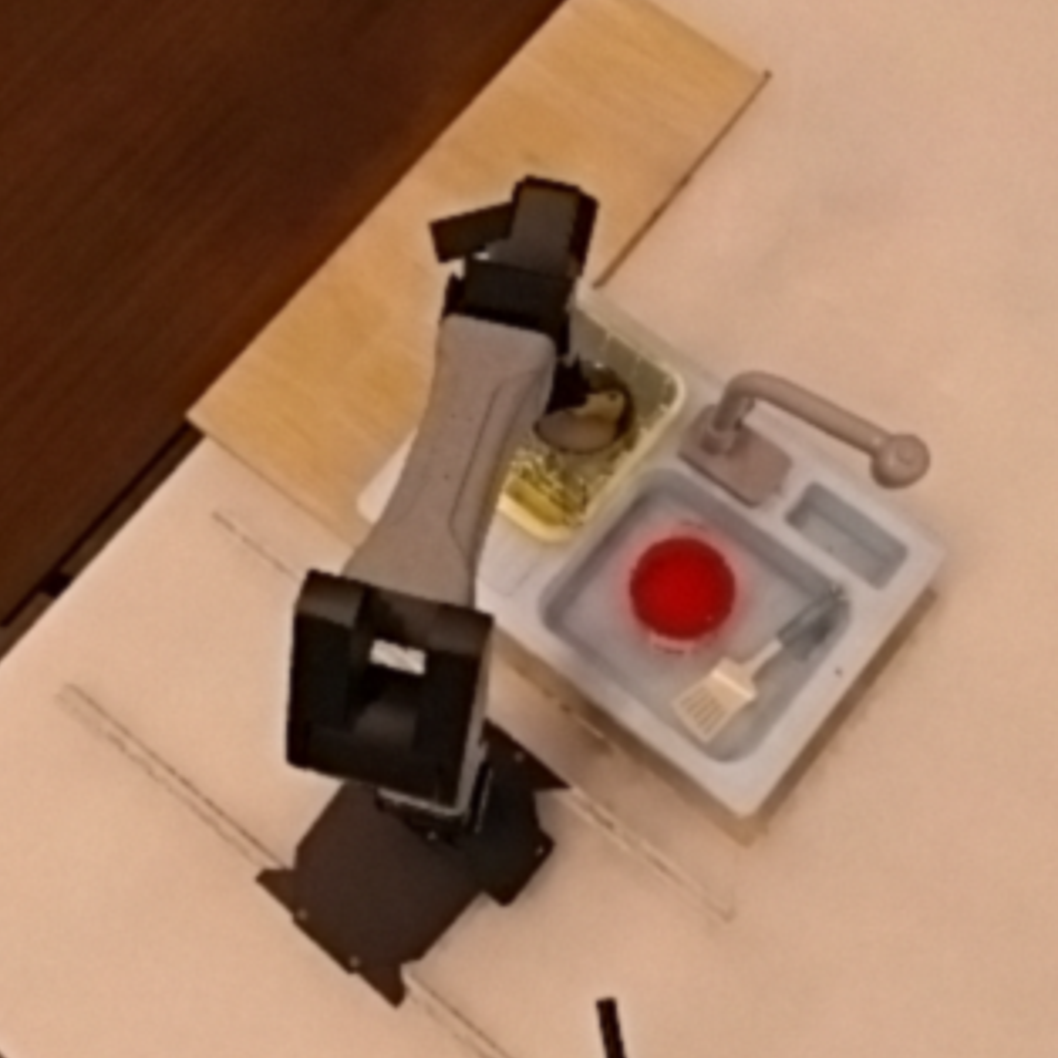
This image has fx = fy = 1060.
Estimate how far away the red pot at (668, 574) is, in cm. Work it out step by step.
Actual size ≈ 9.4 cm
Edges: (643, 551), (718, 626)
Size in the image = √((718 - 643)² + (626 - 551)²) = 106 px
Depth = focal length · actual size / size in the image = 1060 · 9.4 / 106 = 94.0 cm
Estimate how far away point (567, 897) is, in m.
0.902
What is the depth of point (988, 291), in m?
1.009
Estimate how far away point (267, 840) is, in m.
0.923
